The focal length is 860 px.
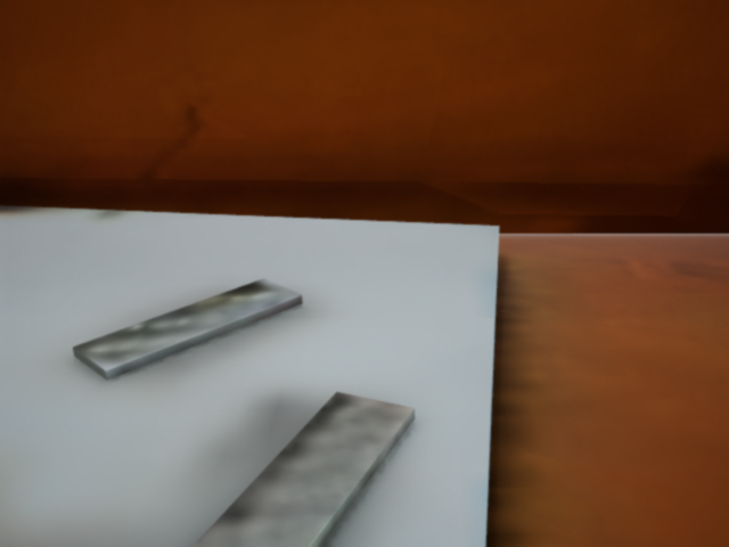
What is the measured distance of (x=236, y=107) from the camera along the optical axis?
34.7 cm

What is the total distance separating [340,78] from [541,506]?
21.5cm

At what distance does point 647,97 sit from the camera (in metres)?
0.335

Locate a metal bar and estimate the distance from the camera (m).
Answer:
[309,498], 0.162 m

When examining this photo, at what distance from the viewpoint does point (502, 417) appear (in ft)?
0.656

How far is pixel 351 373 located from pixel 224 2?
18.7 cm

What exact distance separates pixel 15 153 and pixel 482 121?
7.64 inches

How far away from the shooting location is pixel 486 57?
33.5 centimetres

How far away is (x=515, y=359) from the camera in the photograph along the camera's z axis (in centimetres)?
22.6

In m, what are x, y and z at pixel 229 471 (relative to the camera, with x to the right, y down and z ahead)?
(-0.028, 0.041, 0.177)

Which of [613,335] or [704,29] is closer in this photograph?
[613,335]

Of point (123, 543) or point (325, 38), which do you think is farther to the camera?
point (325, 38)

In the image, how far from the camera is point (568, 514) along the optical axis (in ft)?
0.552

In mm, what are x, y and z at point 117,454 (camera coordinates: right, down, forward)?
(-53, 39, 185)

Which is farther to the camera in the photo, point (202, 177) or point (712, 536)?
point (202, 177)

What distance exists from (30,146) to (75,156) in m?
0.019

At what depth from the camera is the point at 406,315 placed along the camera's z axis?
242 mm

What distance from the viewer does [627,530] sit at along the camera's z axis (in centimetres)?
16.4
